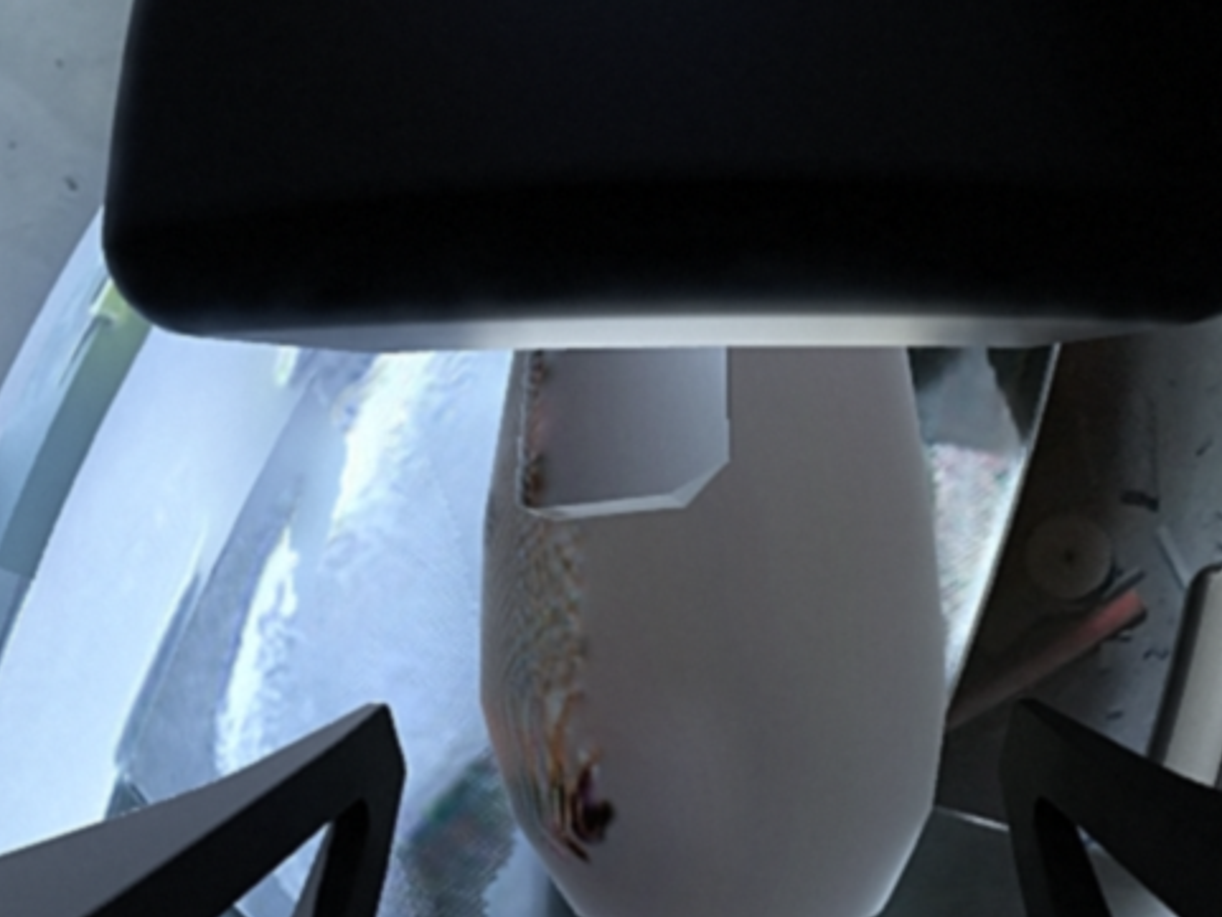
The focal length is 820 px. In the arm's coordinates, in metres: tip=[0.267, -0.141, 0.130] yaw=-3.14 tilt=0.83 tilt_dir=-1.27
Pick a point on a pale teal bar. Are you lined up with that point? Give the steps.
Pale teal bar: at (67, 400)
Going straight down, the gripper lands at: (766, 753)
Error right in the image ≈ -0.265 m
Error up in the image ≈ 0.111 m
Image right, in the arm's axes = (cos(yaw), sin(yaw)) = (cos(-3.14), sin(-3.14)) = (-1.000, -0.002)
Image up, in the arm's axes = (-sin(yaw), cos(yaw)) = (0.002, -1.000)
Move = error right × image right + error up × image up = -0.265 × (-1.000, -0.002) + 0.111 × (0.002, -1.000) = (0.265, -0.110) m
New position = tip + move = (0.267, -0.141) + (0.265, -0.110) = (0.532, -0.251) m
Length of the move = √(0.265² + (-0.110)²) = 0.287 m
Lined up (within 0.02 m)? 0.287 ≥ 0.02, so no
